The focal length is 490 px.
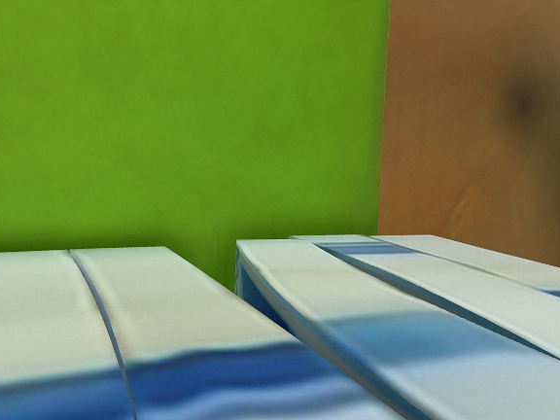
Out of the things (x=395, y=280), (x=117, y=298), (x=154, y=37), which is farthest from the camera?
(x=154, y=37)

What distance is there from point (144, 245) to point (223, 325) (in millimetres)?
70

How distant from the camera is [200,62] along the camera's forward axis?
0.13 meters

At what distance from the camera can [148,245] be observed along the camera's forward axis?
0.13 metres

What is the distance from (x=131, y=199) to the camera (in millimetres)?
129

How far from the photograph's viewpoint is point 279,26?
0.15 meters

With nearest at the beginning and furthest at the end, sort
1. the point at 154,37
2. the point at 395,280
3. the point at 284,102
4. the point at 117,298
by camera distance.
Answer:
the point at 117,298 < the point at 395,280 < the point at 154,37 < the point at 284,102

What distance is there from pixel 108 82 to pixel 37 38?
18mm

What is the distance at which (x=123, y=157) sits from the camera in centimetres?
12.7

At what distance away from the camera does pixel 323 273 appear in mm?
98

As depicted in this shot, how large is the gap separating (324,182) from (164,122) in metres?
0.06

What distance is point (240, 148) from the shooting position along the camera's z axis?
0.14 m

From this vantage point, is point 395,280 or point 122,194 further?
point 122,194

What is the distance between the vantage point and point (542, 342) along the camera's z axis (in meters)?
0.07

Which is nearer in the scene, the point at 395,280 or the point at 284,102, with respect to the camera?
the point at 395,280

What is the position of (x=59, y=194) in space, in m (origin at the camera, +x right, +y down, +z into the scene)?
(-0.054, -0.004, 0.120)

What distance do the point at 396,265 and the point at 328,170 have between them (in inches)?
2.24

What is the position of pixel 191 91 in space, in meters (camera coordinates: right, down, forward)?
(-0.024, -0.032, 0.134)

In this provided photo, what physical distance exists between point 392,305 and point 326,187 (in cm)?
8.6

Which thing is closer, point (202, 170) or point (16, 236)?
point (16, 236)

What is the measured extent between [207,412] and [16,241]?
0.09 meters

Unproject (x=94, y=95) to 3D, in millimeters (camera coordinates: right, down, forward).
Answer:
(-46, -28, 121)

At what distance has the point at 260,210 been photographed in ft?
0.49
